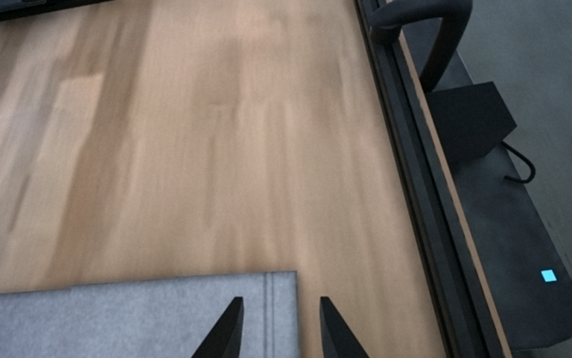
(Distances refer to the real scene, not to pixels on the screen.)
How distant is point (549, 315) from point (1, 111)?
1.671ft

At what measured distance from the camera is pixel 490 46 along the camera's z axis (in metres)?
1.138

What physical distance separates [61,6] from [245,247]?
0.344 meters

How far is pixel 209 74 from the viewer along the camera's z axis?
251mm

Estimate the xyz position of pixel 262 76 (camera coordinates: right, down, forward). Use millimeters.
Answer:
(-20, -86, 242)

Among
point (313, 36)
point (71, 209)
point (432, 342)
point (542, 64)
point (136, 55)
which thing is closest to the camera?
point (432, 342)

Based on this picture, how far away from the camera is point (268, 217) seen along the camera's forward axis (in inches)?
7.54

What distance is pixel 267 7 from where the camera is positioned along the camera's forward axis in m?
0.276

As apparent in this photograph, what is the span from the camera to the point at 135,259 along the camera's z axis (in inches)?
7.56

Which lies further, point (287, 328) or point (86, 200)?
point (86, 200)

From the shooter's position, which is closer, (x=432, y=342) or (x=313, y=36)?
(x=432, y=342)

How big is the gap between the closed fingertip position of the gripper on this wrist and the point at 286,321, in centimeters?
4.1

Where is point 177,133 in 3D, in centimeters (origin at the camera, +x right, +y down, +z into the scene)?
(-8.7, -3.6, 22.9)

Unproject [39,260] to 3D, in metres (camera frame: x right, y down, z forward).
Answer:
(-0.173, 0.057, 0.201)

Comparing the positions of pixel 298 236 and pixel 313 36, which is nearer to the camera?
pixel 298 236

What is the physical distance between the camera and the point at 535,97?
1024 millimetres

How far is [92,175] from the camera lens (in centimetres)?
22.4

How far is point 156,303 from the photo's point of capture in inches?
6.83

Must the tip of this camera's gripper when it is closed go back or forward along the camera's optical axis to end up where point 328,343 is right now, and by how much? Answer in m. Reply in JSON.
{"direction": "back", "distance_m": 0.022}

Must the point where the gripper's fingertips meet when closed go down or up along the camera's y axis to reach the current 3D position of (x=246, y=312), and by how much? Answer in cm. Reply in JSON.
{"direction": "down", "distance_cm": 2.1}

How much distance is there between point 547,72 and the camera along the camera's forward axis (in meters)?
1.058

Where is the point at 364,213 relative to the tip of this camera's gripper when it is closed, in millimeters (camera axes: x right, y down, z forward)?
(52, -34, 57)

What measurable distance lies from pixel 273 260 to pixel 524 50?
56.15 inches

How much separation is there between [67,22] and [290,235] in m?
0.338

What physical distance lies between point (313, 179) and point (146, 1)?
0.275m

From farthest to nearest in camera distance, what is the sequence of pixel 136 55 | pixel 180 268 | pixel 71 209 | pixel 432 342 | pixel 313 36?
1. pixel 136 55
2. pixel 313 36
3. pixel 71 209
4. pixel 180 268
5. pixel 432 342
